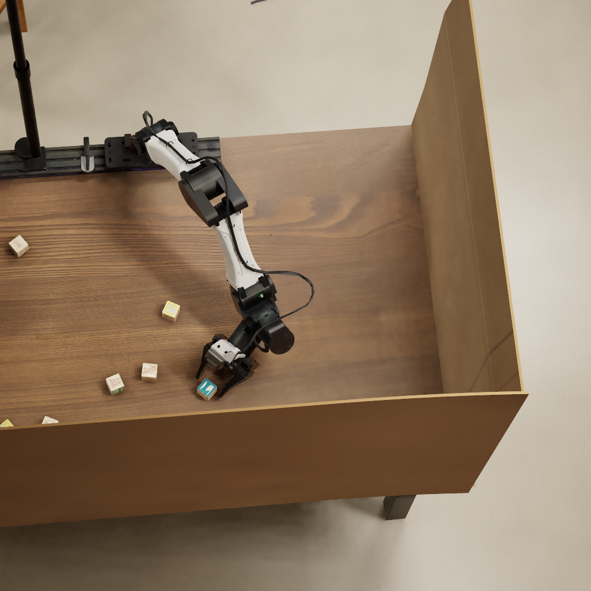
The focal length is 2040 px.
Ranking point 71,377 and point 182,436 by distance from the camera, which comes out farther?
Point 71,377.
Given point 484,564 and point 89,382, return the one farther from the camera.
Point 484,564.
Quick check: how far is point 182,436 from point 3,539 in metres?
1.42 m.
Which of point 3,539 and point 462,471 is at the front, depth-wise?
Point 462,471.
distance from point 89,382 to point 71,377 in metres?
0.04 m.
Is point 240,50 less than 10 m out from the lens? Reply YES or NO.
YES.
